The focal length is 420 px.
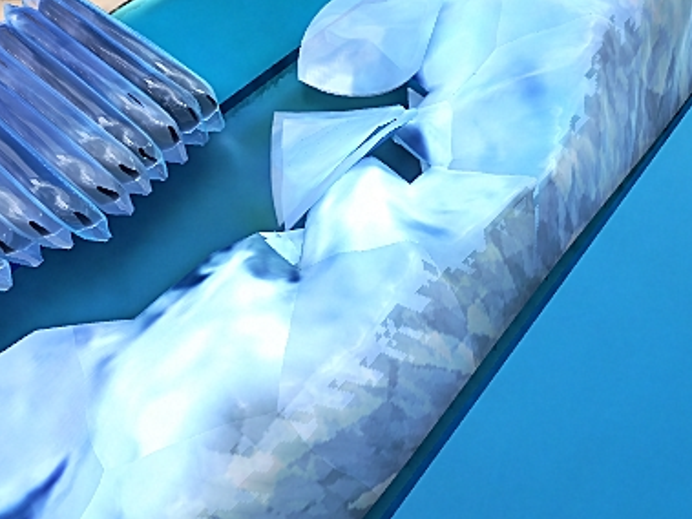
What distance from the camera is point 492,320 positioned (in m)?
0.326

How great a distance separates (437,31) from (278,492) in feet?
1.236

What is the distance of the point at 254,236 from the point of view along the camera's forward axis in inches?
13.45

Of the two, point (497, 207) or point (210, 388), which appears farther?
point (497, 207)

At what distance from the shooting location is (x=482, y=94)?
33.2cm

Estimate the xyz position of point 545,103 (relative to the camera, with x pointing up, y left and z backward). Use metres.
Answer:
(0.121, -0.154, -0.320)

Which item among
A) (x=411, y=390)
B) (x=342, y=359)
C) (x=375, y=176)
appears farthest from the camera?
(x=375, y=176)

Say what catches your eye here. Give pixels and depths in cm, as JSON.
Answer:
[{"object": "plastic bag", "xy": [387, 31], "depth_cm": 36.9}, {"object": "crumpled bag", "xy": [661, 75], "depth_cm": 37.5}, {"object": "bagged housing", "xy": [77, 205], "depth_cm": 27.1}]

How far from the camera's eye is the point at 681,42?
37.0 cm

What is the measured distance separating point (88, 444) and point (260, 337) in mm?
120

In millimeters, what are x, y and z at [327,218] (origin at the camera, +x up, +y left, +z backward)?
(33, 14, -329)

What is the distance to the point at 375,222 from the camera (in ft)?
0.960

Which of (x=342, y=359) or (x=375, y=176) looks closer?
(x=342, y=359)

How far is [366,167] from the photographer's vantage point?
351mm

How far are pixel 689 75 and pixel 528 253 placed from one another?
0.293 m

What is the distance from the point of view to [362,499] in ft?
0.952

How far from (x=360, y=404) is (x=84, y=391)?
0.175 m

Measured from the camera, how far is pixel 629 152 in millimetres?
386
